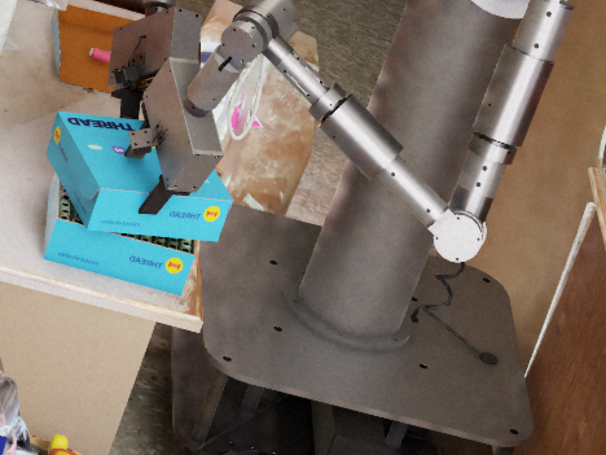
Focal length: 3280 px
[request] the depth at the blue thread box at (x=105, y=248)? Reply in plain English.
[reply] Maybe 4.24 m.
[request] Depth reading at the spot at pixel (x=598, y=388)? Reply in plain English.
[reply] Somewhere near 4.45 m.
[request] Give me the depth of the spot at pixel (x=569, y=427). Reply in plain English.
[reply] It's about 4.54 m away.
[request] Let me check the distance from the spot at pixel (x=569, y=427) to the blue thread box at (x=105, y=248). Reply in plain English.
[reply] Straight line: 0.74 m.
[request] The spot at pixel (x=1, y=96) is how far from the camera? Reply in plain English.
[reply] About 4.59 m from the camera.
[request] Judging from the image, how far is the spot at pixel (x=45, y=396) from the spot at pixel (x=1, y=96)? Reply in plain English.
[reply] That's roughly 0.51 m.
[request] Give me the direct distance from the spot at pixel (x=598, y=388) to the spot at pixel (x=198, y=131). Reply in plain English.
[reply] Somewhere around 0.73 m.
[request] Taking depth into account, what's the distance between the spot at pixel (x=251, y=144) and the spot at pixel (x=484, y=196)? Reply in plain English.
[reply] Estimated: 1.09 m.
